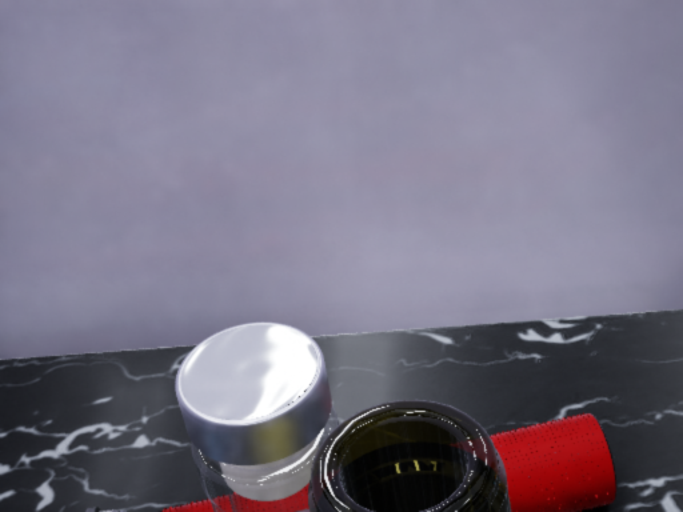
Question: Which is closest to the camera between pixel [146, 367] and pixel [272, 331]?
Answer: Pixel [272, 331]

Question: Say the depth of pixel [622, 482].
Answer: 0.557 m

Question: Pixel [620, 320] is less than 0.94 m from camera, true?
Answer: Yes

